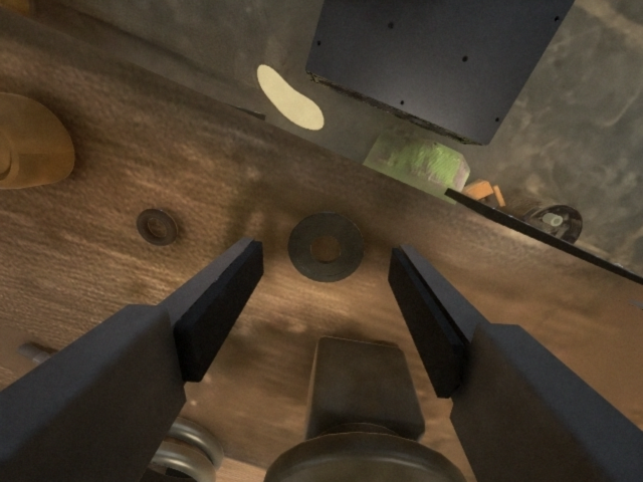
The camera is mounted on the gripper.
What is the true 3D distance from the dark ring at (x=167, y=238) to the dark washer at (x=326, y=269)? -> 5.9 cm
What is the true 3D distance from the surface at (x=350, y=44) to the surface at (x=480, y=451)? -> 72.6 cm
What is the true 3D distance from the surface at (x=387, y=362) to the surface at (x=335, y=432)? -> 3.3 cm
What is the true 3D distance from the surface at (x=349, y=413) to the surface at (x=39, y=115)? -> 13.0 cm
